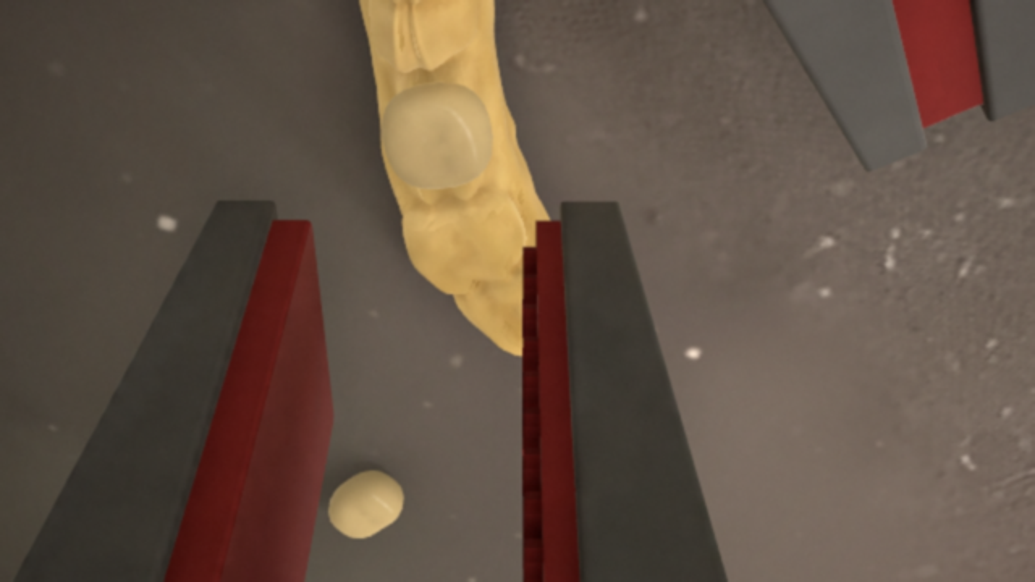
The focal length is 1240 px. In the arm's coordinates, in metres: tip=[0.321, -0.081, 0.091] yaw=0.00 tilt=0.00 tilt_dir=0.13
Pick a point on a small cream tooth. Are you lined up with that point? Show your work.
Small cream tooth: pixel (364, 511)
Spot straight below the gripper: (435, 206)
Gap right in the picture ≈ -0.011 m
Gap up in the picture ≈ -0.047 m
Picture right, in the arm's axes = (cos(yaw), sin(yaw)) = (cos(0.00), sin(0.00)) = (1.000, 0.000)
Picture up, in the arm's axes = (-sin(yaw), cos(yaw)) = (0.000, 1.000)
Move = gap right × picture right + gap up × picture up = -0.011 × (1.000, 0.000) + (-0.047) × (0.000, 1.000) = (-0.011, -0.047) m
Goal = tip + move = (0.321, -0.081) + (-0.011, -0.047) = (0.310, -0.128) m
Distance to move = √((-0.011)² + (-0.047)²) = 0.048 m
Lined up (within 0.02 m)? 0.048 ≥ 0.02, so no
